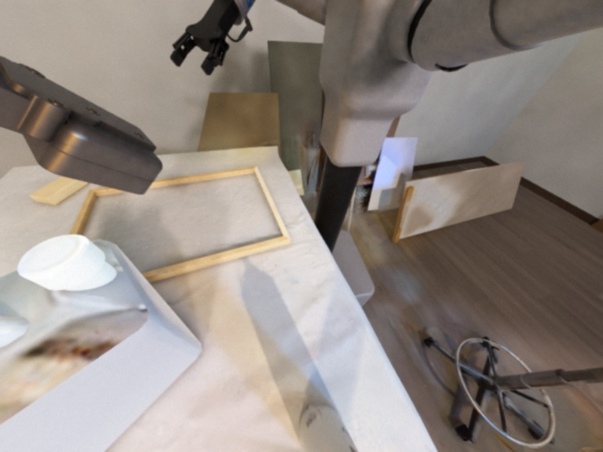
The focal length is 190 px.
[request] I'm trying to figure out if the pale yellow block near (67, 187) or the rectangular panel near (418, 198) is closer to the camera. Which?
[reply] The pale yellow block.
[request] Compute the depth of pixel (369, 158) in camera coordinates. (in cm)
[reply] 56.9 centimetres.
[request] Check whether pixel (122, 133) lies at a greater depth than pixel (210, 24).
[reply] No.
[request] What is the distance between the camera and pixel (296, 92)? (in cm)
[reply] 117.6 centimetres.
[request] Can you measure the pale yellow block near (67, 187) to the rectangular panel near (418, 198)? (in cm)
[reply] 168.0 centimetres.
